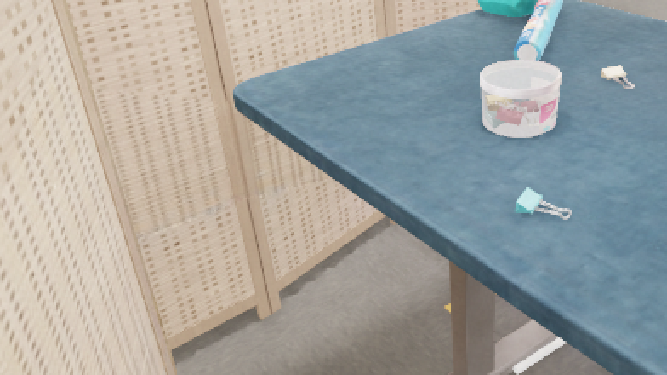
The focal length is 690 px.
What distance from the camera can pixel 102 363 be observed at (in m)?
0.752

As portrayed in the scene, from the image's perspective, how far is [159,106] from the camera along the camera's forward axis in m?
1.371

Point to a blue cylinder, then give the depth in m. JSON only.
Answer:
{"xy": [536, 40], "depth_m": 1.010}

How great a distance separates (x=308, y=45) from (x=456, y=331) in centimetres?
70.9

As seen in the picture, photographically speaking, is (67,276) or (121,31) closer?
(67,276)

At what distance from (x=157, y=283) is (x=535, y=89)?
100.7 centimetres

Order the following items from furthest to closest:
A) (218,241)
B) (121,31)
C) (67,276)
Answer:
(218,241), (121,31), (67,276)

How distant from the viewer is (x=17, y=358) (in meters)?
0.572

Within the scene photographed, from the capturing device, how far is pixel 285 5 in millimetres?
1477

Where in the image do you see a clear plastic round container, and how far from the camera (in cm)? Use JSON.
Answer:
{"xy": [506, 120], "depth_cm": 82.8}

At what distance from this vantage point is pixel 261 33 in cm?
145.6

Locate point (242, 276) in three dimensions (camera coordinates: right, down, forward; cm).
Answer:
(-21.0, 20.8, 165.6)

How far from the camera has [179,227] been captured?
1.505 metres

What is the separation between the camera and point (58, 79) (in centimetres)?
71.7

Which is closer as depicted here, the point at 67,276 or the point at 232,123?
the point at 67,276

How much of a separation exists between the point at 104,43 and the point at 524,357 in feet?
3.494

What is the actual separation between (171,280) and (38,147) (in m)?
0.929

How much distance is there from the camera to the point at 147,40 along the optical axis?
1.306 metres

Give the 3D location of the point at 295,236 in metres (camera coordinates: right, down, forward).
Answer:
(-0.092, 0.119, 1.729)
